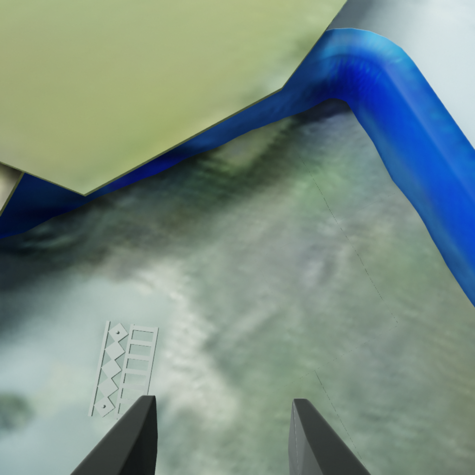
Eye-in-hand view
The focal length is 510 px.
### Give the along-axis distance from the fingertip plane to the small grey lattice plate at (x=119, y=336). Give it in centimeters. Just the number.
4.9

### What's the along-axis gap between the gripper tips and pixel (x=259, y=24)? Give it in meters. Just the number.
0.090

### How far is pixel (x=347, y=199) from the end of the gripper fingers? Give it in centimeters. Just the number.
9.5

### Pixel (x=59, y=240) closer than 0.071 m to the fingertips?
No

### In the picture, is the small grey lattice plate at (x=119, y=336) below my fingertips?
No

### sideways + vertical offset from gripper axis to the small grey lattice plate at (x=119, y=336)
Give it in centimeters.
3.3 to the left, 1.4 down

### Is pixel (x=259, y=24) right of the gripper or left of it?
right

